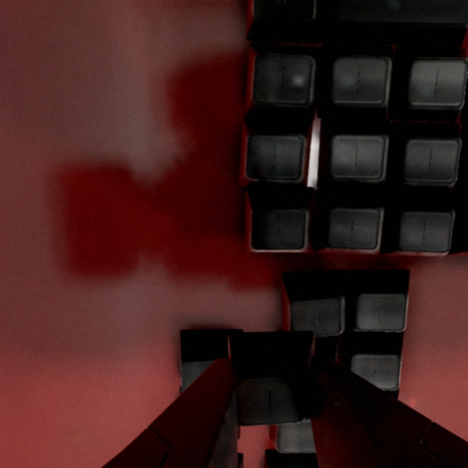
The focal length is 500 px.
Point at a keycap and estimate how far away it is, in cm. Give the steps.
Position in the image: (287, 384)
Edge pixels: (271, 331), (273, 424)
Size in the image = √((273 - 271)² + (424 - 331)²) = 93 px
Real size ≈ 1.8 cm
Distance from the camera = focal length · real size / size in the image = 500 · 1.8 / 93 = 9.7 cm
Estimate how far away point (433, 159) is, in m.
0.126
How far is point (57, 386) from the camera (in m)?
0.150
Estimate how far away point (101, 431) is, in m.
0.154
